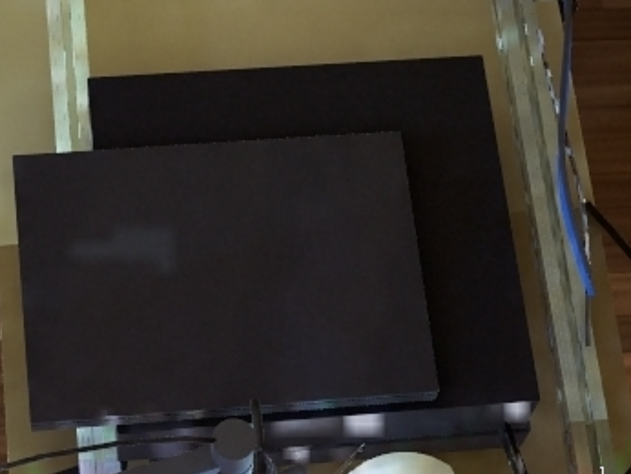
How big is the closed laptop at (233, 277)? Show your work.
Real size ≈ 35.8 cm
Opposite edges: (22, 293), (419, 263)
Size in pixels = √((419 − 22)² + (293 − 263)²) = 398 px
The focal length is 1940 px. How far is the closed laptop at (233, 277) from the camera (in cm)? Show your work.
Depth = focal length × real size ÷ size in pixels = 1940 × 35.8 ÷ 398 = 174.5 cm
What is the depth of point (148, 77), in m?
1.84
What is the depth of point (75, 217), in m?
1.75
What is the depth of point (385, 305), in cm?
174.7
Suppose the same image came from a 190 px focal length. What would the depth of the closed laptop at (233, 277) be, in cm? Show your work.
Depth = focal length × real size ÷ size in pixels = 190 × 35.8 ÷ 398 = 17.1 cm
